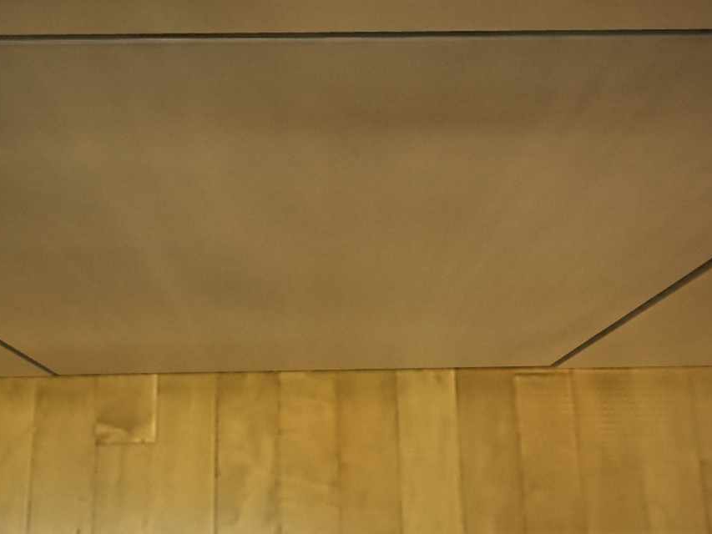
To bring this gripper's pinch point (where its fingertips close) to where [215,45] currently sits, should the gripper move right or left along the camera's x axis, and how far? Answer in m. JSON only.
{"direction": "left", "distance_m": 0.040}

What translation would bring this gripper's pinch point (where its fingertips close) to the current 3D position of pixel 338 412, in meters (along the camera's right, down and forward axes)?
(-0.017, 0.124, 0.777)

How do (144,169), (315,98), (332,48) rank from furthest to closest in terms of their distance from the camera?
(144,169), (315,98), (332,48)

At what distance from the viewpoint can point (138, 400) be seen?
2.858 feet

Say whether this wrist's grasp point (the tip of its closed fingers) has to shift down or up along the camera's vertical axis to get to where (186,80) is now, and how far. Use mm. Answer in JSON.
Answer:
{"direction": "up", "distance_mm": 73}

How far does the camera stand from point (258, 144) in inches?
12.72

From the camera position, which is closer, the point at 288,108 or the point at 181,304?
the point at 288,108

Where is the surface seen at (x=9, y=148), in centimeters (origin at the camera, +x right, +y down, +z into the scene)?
(-12.3, -4.2, 31.8)

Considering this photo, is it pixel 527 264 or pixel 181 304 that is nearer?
pixel 527 264

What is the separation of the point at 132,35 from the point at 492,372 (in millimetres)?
694

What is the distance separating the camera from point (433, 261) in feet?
1.56

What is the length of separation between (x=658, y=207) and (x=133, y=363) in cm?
47.6

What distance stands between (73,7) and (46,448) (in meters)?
0.70

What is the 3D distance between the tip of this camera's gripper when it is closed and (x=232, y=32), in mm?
172

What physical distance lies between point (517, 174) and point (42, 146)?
0.589 feet

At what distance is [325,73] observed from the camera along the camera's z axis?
273mm

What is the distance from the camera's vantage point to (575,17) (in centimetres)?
24.8

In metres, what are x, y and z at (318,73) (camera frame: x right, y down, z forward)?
(-0.011, -0.058, 0.273)

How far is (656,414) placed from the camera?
2.930ft

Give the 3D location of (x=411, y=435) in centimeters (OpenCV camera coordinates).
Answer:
(5.4, 16.3, 87.5)

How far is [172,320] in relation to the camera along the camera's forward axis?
594 millimetres

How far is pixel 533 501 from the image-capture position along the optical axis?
864 millimetres

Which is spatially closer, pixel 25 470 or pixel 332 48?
pixel 332 48

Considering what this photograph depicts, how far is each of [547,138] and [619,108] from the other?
0.099 feet

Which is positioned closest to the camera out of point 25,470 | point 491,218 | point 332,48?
point 332,48

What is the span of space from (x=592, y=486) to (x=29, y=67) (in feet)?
2.42

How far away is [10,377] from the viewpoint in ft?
2.86
